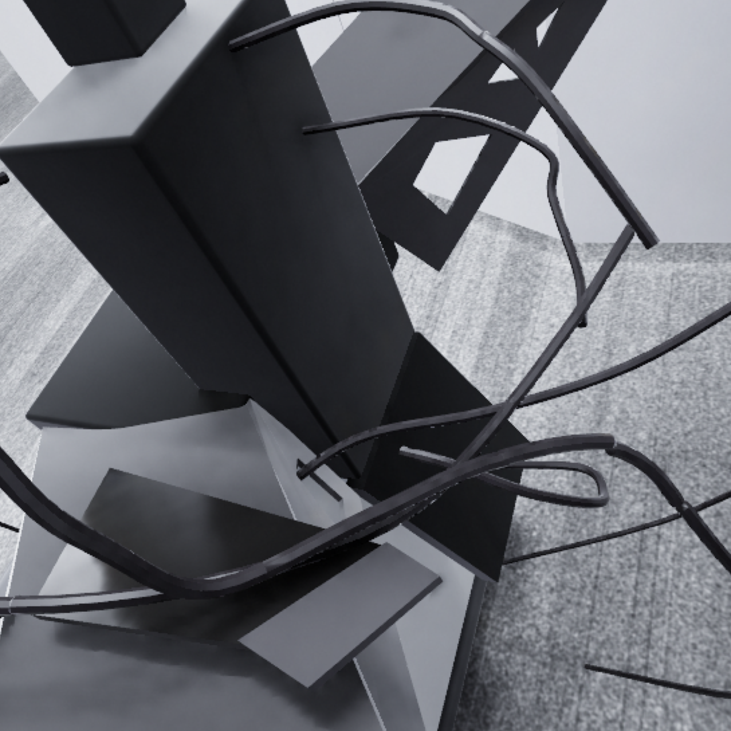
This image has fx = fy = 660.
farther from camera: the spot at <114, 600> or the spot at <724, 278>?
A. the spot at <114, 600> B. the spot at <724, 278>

B.

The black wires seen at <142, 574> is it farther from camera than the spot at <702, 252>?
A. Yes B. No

B.

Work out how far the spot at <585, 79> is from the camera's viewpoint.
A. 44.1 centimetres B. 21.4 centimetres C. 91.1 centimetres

C.

